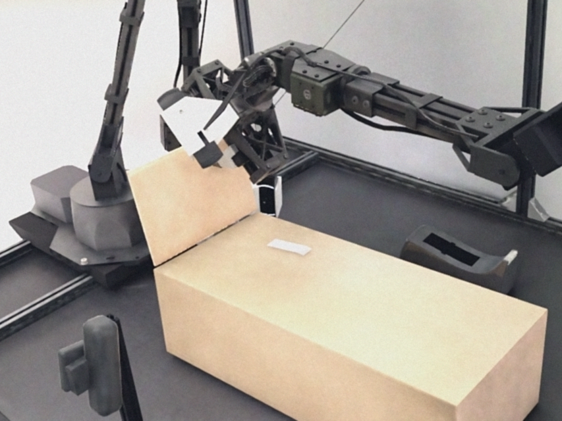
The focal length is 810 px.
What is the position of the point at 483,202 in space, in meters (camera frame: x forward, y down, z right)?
(1.274, -0.013, 0.319)

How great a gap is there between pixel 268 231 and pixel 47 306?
34.3 cm

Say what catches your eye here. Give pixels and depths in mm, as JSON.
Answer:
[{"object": "light tan box", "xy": [309, 321], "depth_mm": 861}]

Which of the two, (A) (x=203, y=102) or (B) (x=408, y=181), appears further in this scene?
(B) (x=408, y=181)

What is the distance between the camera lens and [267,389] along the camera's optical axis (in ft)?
3.02

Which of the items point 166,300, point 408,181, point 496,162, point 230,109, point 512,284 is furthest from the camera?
point 408,181

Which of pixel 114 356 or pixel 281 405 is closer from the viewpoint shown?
pixel 114 356

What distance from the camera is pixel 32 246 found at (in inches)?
51.59

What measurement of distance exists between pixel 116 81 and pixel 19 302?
0.35 m

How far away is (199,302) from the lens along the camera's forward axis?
3.093ft

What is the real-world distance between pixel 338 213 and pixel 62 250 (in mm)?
436

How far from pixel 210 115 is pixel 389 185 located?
1.922 ft

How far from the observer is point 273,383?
0.91 metres

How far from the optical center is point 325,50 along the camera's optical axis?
84.0cm

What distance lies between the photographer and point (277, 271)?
3.139ft

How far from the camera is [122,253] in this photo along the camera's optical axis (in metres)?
1.20

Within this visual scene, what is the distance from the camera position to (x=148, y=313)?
1.13 meters

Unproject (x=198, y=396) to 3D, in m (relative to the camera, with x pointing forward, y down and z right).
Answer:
(0.970, 0.222, -0.098)
